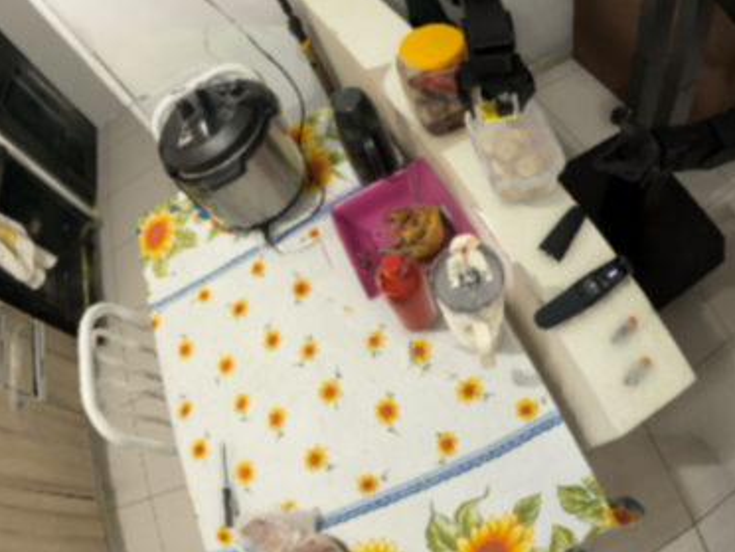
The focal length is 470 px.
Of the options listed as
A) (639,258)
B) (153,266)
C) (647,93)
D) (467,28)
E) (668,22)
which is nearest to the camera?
(467,28)

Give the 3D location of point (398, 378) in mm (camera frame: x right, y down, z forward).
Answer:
(60, 195, 890)

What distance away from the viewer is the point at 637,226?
126.6cm

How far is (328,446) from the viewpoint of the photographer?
86.8 centimetres

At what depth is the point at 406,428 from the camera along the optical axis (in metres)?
0.846

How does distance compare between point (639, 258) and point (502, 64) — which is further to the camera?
point (639, 258)

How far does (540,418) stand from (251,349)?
23.83 inches

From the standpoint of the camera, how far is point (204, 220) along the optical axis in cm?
119.8

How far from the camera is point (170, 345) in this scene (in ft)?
3.484

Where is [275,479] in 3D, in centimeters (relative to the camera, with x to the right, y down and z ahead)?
(-17.1, 40.3, 86.4)

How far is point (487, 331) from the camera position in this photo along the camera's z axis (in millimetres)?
651

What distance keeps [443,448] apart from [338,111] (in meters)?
0.650

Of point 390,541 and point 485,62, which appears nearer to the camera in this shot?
point 485,62

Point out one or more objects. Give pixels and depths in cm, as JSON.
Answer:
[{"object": "white chair", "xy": [115, 438], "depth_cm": 84.0}, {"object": "clear plastic container", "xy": [542, 159], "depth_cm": 72.0}, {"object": "steel pressure cooker", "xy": [257, 190], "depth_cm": 100.9}, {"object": "black handheld gadget", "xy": [599, 287], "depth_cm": 67.4}]

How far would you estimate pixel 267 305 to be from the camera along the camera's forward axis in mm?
1035

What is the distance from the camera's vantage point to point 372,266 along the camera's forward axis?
3.177 feet

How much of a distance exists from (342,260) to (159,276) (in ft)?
1.678

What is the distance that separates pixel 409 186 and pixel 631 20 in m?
1.289
